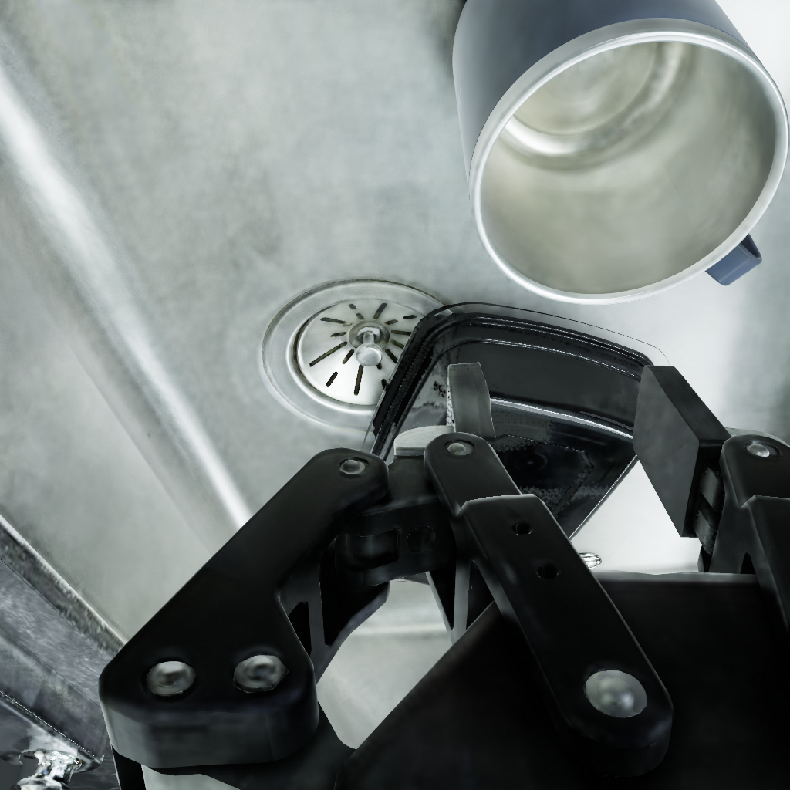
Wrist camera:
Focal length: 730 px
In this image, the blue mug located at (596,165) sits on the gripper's right.
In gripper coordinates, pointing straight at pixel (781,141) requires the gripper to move up.
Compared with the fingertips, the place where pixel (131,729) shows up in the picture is lower.
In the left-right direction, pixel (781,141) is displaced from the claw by 6.7 centimetres to the right.
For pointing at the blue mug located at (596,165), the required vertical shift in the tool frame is up.
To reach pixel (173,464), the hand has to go left.
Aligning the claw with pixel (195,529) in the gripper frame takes 16.9 centimetres to the left and 20.1 centimetres down.
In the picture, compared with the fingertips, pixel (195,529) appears lower.
